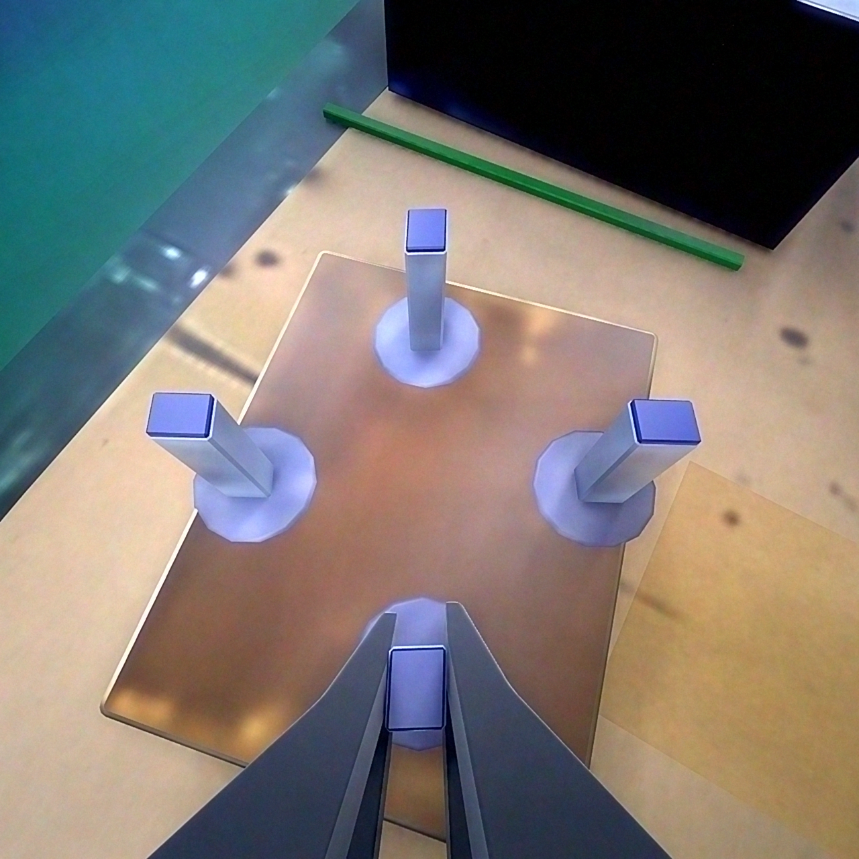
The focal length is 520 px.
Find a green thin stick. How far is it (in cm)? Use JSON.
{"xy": [633, 223], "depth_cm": 21.8}
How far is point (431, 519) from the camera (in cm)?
13.9
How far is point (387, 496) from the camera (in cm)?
14.2
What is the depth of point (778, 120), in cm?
17.6
